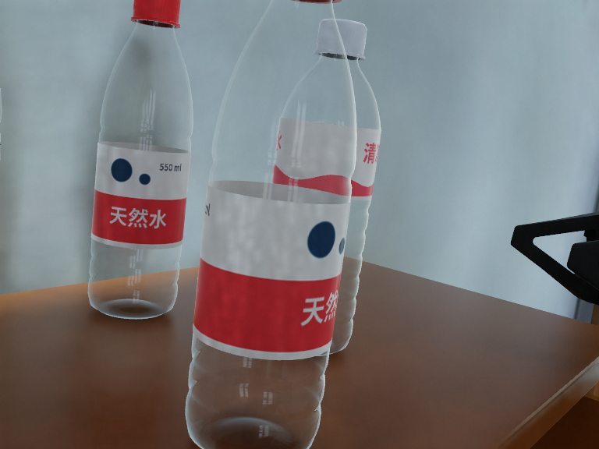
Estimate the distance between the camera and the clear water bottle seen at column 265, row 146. 25.3 cm.
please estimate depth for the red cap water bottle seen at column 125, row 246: 43.2 cm.
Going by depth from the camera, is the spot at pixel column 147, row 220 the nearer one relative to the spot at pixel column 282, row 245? No.
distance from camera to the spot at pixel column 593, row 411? 54.3 cm.
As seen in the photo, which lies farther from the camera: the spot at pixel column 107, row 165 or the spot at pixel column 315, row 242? The spot at pixel column 107, row 165.
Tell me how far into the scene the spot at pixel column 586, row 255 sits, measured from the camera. 36.8 cm.
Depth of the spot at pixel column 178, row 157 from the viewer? 43.8 cm.
